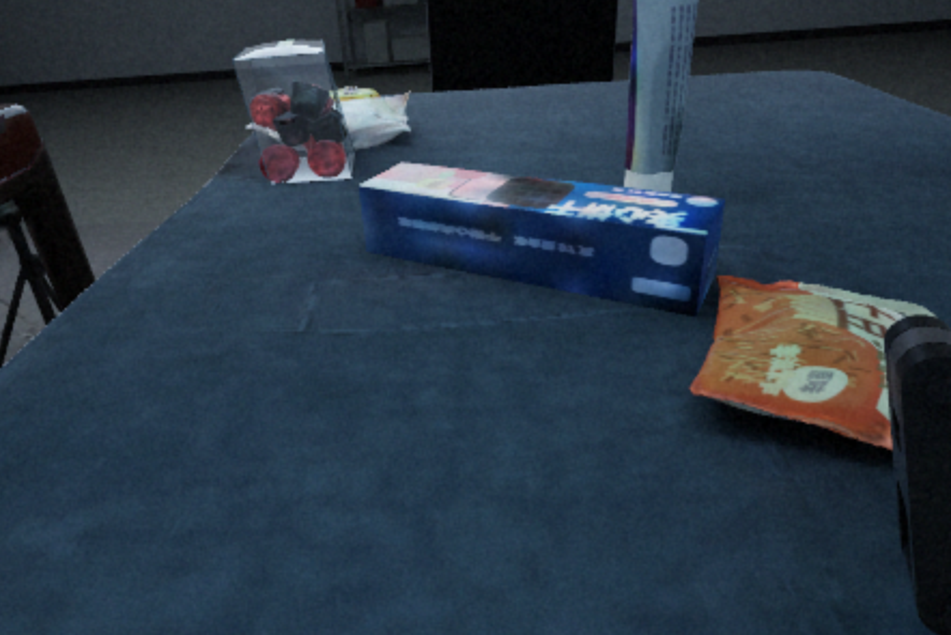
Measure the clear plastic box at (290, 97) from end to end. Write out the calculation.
Physical span ~ 12.0 cm
Opposite edges: (277, 43), (312, 180)
Apparent span = sqrt((312 - 277)**2 + (180 - 43)**2) = 141 px
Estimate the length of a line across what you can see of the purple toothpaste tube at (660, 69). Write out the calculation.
Physical span ~ 3.9 cm
Opposite edges: (630, 68), (690, 70)
Apparent span = sqrt((690 - 630)**2 + (70 - 68)**2) = 60 px
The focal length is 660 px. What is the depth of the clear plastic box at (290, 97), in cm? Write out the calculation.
Depth = focal length * physical span / apparent span = 660 * 12.0 / 141 = 56.2 cm
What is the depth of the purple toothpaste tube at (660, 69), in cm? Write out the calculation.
Depth = focal length * physical span / apparent span = 660 * 3.9 / 60 = 42.9 cm
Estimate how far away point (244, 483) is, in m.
0.260
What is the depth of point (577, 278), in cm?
37.1
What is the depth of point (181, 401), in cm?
31.1
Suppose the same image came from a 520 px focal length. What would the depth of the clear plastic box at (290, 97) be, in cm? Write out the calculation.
Depth = focal length * physical span / apparent span = 520 * 12.0 / 141 = 44.3 cm
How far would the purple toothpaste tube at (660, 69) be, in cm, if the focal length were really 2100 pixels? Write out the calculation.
Depth = focal length * physical span / apparent span = 2100 * 3.9 / 60 = 136.5 cm
